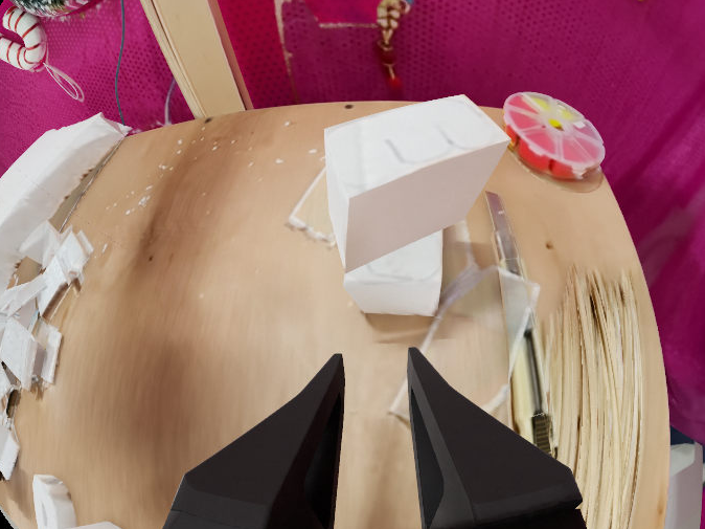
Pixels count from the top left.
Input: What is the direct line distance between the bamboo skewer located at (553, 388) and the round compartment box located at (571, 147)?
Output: 19.9 centimetres.
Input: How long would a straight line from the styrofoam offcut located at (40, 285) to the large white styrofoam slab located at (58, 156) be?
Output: 14.7 centimetres.
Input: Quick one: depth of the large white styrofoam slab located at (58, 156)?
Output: 22.8 centimetres.
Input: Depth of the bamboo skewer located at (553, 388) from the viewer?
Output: 15.0 centimetres.
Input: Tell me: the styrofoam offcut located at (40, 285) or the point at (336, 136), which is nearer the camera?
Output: The point at (336, 136).
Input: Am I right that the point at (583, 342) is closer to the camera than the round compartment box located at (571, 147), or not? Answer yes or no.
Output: Yes.
